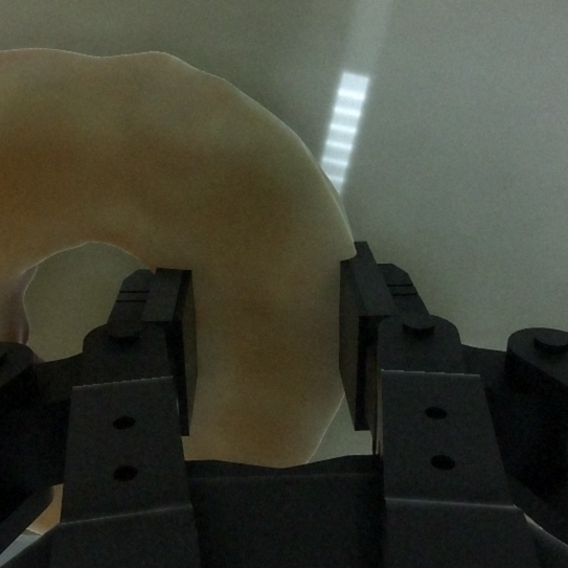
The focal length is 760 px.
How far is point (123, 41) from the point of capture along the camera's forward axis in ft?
0.535

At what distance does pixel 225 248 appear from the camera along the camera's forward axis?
0.137 meters

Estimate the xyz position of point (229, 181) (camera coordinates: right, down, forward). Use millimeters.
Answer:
(-10, -18, 133)

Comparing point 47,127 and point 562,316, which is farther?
point 562,316

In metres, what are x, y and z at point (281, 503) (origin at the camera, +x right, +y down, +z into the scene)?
(0.000, 0.023, 0.081)

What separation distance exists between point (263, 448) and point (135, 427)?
0.068m

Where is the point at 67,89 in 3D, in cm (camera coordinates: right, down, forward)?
(-3.6, -3.2, 12.5)

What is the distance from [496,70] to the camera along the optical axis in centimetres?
16.9

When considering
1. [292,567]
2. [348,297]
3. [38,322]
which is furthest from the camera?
[38,322]

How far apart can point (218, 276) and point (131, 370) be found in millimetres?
39

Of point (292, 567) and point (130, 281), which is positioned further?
point (130, 281)

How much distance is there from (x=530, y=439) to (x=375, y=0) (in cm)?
10.0

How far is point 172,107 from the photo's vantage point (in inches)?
5.08

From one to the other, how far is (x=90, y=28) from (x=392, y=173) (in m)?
0.074

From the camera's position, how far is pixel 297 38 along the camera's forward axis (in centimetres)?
16.5

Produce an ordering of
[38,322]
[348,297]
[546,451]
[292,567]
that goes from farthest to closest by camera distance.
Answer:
[38,322], [348,297], [546,451], [292,567]

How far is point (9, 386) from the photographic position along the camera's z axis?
10.2 cm

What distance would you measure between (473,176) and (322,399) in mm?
65

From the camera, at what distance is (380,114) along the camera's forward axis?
170 mm

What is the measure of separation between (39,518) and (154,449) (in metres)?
0.086

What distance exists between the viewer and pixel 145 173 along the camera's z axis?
5.16 inches

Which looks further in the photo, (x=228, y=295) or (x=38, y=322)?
(x=38, y=322)

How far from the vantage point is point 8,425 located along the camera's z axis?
0.105 meters
